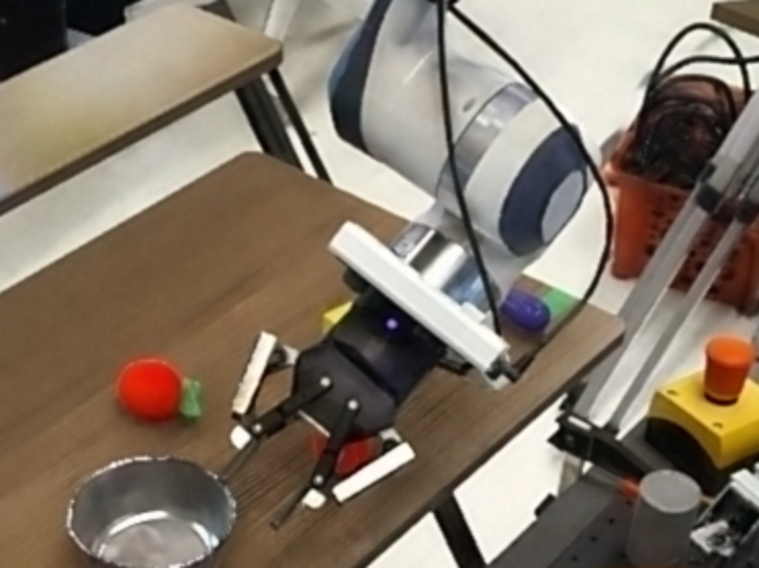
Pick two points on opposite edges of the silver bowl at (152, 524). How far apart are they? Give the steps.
True size ≈ 11.4 cm
Edges: (69, 528), (232, 528)
Size in the image = 232 − 69 = 163 px
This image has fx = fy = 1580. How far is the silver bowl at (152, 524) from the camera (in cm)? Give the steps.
Distance = focal length × true size / size in the image = 1580 × 11.4 / 163 = 110.5 cm
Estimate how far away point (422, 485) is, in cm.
122.3
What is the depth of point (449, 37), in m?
1.047
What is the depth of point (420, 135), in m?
1.028
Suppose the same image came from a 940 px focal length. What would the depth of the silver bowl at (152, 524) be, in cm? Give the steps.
Distance = focal length × true size / size in the image = 940 × 11.4 / 163 = 65.7 cm
